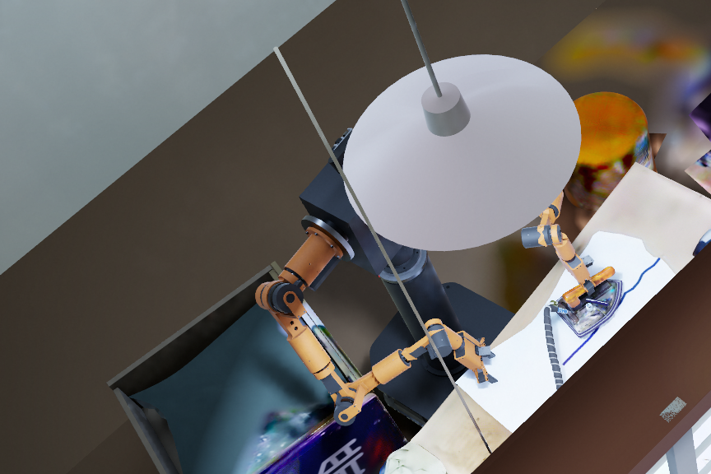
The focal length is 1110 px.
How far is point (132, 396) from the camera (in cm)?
346.6
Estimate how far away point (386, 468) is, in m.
3.164
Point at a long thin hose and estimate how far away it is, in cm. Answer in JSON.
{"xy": [559, 380], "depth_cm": 301.5}
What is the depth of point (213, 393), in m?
3.315
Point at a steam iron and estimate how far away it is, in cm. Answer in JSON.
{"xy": [599, 311], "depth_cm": 321.4}
